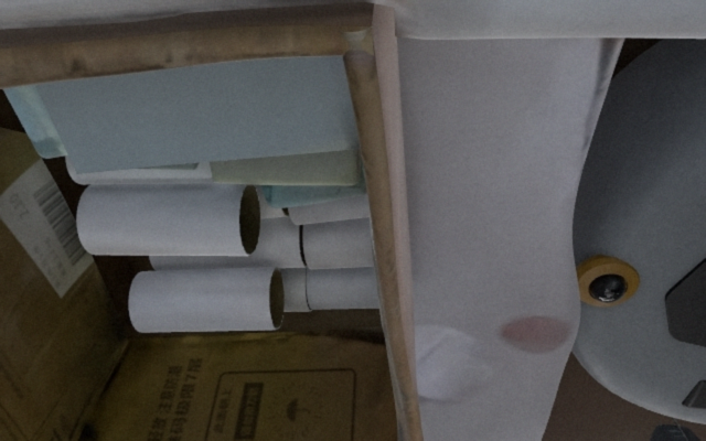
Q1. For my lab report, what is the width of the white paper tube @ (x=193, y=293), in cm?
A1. Just about 4.4 centimetres.

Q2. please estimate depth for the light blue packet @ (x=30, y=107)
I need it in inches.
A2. I'd estimate 11.6 inches.

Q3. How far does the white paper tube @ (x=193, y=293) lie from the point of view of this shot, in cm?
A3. Somewhere near 45.0 centimetres.

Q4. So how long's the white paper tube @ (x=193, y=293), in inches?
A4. 4.3 inches.

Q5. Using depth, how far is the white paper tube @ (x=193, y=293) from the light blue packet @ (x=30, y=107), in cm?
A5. 18.8 centimetres or so.

